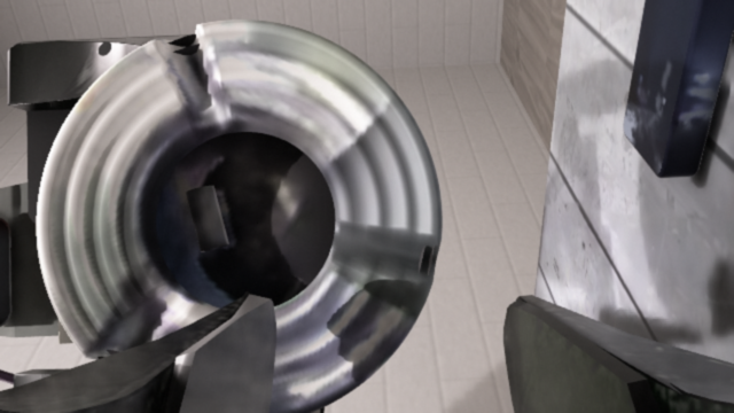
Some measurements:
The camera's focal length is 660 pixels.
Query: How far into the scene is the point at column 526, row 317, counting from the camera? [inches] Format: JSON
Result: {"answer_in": 4.3}
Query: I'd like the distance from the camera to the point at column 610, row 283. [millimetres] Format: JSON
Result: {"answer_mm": 324}
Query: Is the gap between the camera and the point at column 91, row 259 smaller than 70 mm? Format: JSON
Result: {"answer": false}
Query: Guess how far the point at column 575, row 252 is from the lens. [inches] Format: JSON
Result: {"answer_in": 14.9}
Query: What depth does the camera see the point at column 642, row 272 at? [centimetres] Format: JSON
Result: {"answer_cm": 28.4}
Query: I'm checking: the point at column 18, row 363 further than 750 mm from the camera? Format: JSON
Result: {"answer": true}
